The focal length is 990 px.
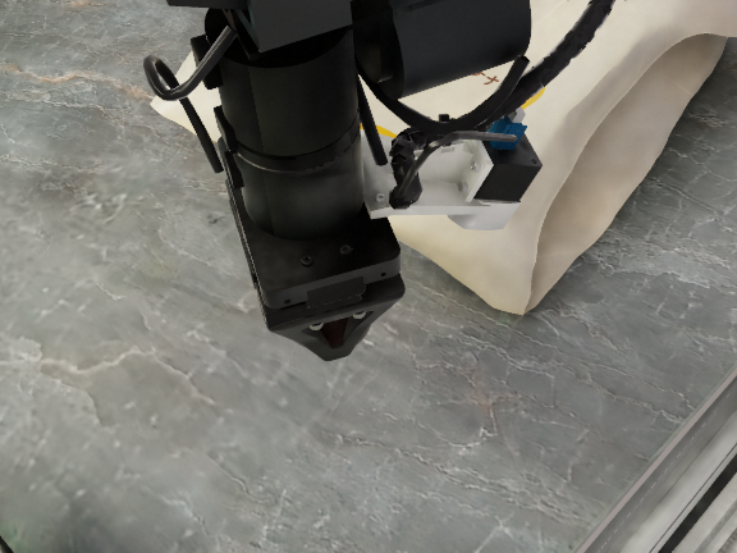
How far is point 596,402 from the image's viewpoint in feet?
1.913

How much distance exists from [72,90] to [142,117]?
0.084 metres

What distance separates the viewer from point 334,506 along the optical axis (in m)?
0.568

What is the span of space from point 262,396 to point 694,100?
0.387 metres

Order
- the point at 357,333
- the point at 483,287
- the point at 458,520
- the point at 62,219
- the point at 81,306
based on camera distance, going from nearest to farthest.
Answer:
the point at 357,333, the point at 458,520, the point at 483,287, the point at 81,306, the point at 62,219

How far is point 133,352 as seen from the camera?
663 millimetres

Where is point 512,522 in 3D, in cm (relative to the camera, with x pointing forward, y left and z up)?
(54.4, -7.9, -13.6)

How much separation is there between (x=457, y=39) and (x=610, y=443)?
0.904ft

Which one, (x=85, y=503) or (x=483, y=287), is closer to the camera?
(x=85, y=503)

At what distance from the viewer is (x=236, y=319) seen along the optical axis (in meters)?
0.667

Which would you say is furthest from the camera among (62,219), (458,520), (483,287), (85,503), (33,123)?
(33,123)

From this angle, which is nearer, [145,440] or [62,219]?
[145,440]

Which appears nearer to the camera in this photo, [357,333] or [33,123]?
[357,333]

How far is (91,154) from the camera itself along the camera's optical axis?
2.624ft

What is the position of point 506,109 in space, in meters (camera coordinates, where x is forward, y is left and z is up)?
(0.459, -0.064, 0.078)

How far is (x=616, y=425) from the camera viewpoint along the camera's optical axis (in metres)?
0.571

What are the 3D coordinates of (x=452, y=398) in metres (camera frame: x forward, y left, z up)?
(0.601, -0.051, -0.074)

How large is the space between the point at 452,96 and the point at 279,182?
0.306 metres

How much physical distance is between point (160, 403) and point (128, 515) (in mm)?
76

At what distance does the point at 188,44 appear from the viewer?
2.872 feet

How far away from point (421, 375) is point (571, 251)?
134mm

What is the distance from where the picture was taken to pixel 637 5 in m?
0.655

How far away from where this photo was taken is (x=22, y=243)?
2.448 ft
